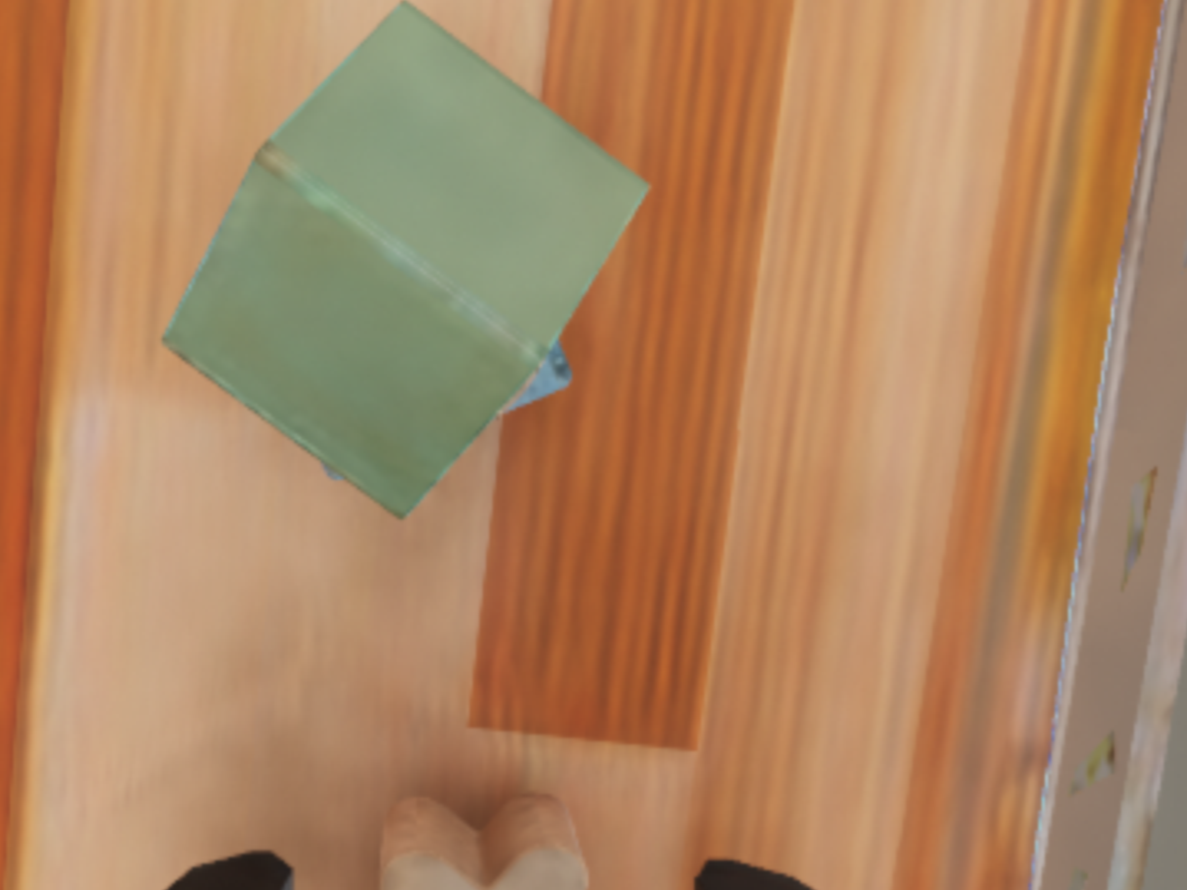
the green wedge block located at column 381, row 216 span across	3 centimeters
